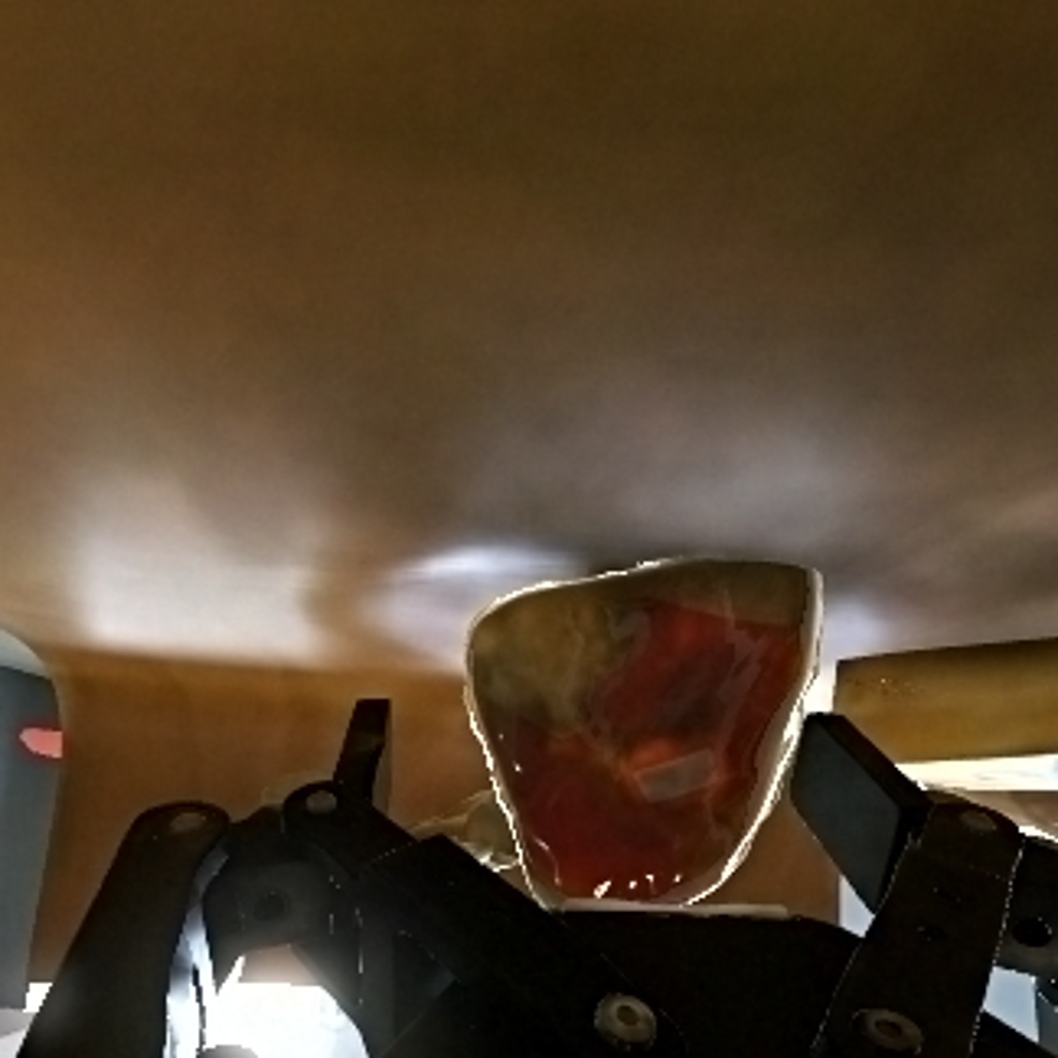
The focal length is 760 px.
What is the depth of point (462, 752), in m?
0.329
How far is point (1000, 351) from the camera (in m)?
0.069
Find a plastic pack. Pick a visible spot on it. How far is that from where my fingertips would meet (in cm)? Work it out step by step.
Where the fingertips would meet: at (585, 725), depth ≈ 17.4 cm
Plastic pack: at (700, 736), depth ≈ 13.4 cm
Forward = object depth - fingertip depth = 13.4 - 17.4 = -4.0 cm
Right of the fingertips ≈ 1.4 cm
Down from the fingertips ≈ -0.2 cm
Straight-line distance = sqrt(forward^2 + right^2 + down^2) = sqrt((-4.0)^2 + 1.4^2 + (-0.2)^2) = 4.2 cm
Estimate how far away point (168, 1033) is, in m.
0.076
